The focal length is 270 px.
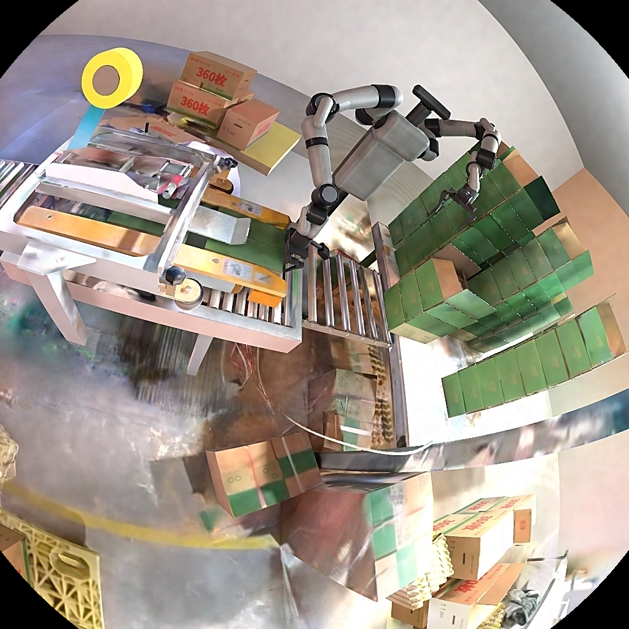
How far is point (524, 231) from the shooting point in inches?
33.68

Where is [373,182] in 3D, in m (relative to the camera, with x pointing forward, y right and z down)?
(1.021, 0.245, -0.550)

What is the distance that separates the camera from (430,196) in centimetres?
114.8

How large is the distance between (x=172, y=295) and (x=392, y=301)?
31.12 inches

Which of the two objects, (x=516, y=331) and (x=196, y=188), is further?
(x=516, y=331)

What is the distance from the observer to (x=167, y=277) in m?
0.51

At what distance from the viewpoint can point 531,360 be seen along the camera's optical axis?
737 millimetres

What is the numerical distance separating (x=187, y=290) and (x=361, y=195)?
83.6cm

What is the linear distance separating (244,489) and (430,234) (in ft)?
4.33

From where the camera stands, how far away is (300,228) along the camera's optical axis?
73.9 centimetres

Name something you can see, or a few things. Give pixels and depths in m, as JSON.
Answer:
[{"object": "box taping machine", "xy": [47, 265], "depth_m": 0.365}, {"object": "green cardboard box", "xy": [546, 351], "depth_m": 0.688}]

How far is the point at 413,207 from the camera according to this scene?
4.096 ft

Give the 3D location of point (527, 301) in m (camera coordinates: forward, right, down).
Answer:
(0.954, 0.956, -0.057)

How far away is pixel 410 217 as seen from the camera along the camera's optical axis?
125.9cm

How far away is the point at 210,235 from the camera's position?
2.276ft

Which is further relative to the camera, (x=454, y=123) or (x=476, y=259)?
(x=476, y=259)

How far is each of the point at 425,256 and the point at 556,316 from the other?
0.83 metres

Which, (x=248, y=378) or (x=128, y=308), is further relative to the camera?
(x=248, y=378)
